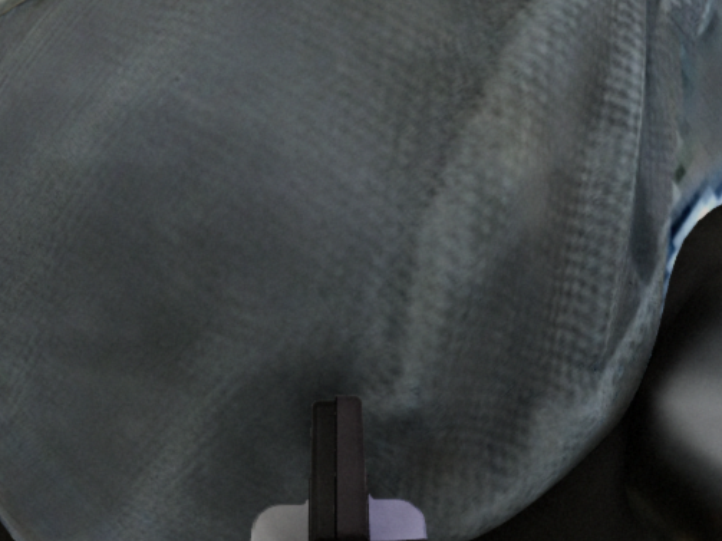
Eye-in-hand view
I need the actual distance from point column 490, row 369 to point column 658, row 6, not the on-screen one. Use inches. 6.2
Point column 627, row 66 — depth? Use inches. 4.5
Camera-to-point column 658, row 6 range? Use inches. 4.8
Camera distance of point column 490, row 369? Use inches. 4.8
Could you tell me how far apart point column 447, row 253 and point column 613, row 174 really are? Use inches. 2.5
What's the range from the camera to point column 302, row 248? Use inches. 4.7
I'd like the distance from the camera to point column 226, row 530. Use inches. 4.8
